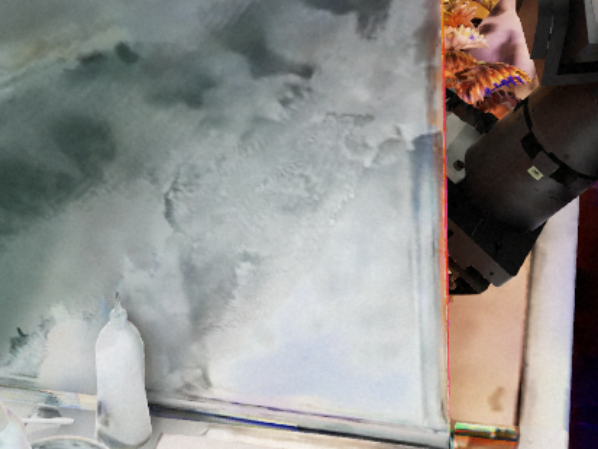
Estimate the extra distance from the camera to pixel (283, 351) compared with pixel (290, 19).
1: 11.6 cm 2: 7.4 cm 3: 3.0 cm 4: 4.7 cm

1

How far does pixel (20, 52) lie from the point of view of this shot?
1: 124.3 cm 2: 48.6 cm 3: 77.7 cm

2

Which of these two is further from the camera: pixel (374, 345), pixel (500, 291)?
1: pixel (500, 291) 2: pixel (374, 345)

1

Pixel (462, 307) is how far from the camera?
1: 139.1 cm 2: 64.9 cm

2

Tell me the distance between the camera and pixel (139, 430).
1: 118.2 cm 2: 58.6 cm

2

Now find how far pixel (139, 430) is from pixel (283, 351).
1: 17.4 cm 2: 10.0 cm

2

Between pixel (290, 19) and pixel (462, 307), how far is it?
1: 69.1 cm 2: 110.3 cm 3: 27.1 cm 4: 43.3 cm

3

